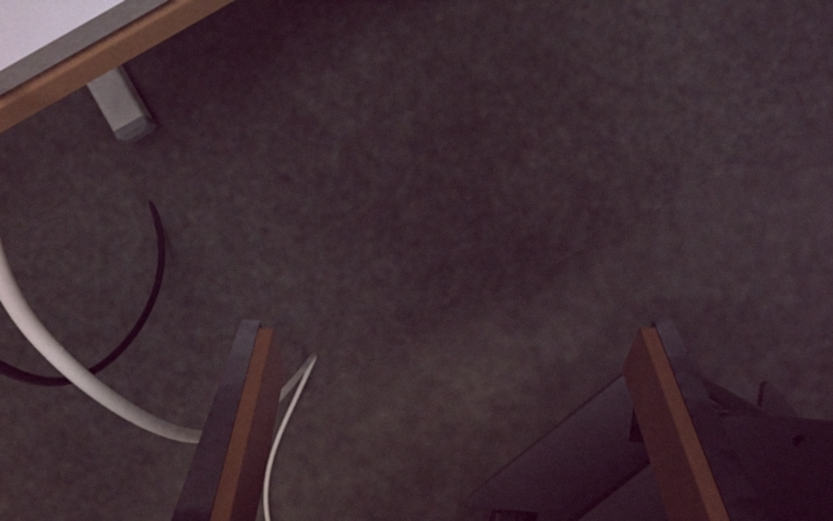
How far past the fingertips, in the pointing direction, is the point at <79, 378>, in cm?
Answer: Approx. 5.7 centimeters.
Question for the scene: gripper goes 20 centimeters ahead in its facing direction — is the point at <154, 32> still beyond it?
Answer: No.
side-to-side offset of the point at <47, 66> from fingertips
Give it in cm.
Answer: 13.9 centimeters to the left.
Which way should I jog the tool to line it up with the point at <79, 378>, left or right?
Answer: Left.
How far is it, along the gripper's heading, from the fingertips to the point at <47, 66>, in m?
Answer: Approx. 0.120 meters.
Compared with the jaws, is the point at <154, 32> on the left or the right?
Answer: Left.
